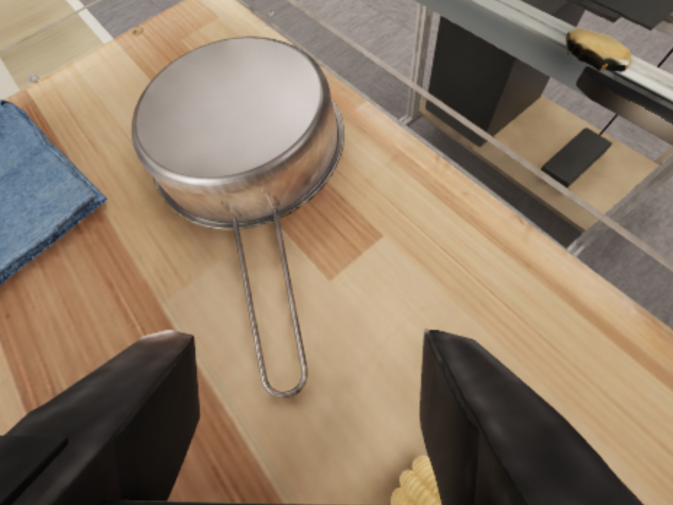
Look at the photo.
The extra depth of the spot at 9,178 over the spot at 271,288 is 28 millimetres.
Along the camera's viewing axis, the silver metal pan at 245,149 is 152 millimetres out.
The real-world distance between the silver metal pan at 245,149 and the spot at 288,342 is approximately 80 millimetres.
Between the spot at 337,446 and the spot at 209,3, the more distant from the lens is the spot at 209,3.
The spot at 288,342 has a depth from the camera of 149 millimetres.
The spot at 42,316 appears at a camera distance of 163 millimetres.
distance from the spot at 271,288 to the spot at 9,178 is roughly 150 millimetres
